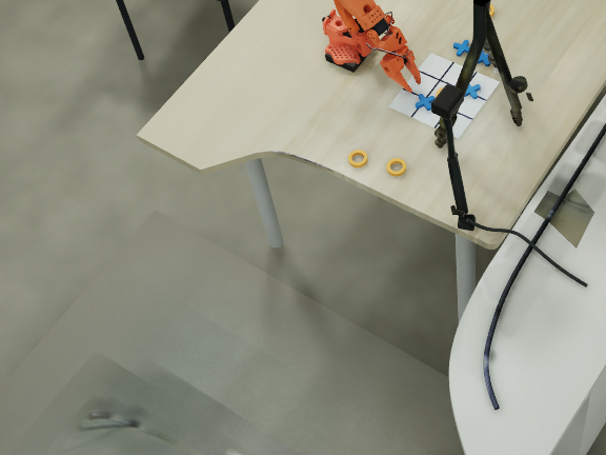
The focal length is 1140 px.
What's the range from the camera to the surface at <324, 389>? Roughly 3.01 metres from the viewpoint.
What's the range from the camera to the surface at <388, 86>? Roughly 2.58 metres from the viewpoint.
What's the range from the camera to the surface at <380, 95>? Roughly 2.57 metres from the viewpoint.
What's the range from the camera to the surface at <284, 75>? Roughly 2.64 metres from the viewpoint.
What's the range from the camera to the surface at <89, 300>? Roughly 3.25 metres from the viewpoint.
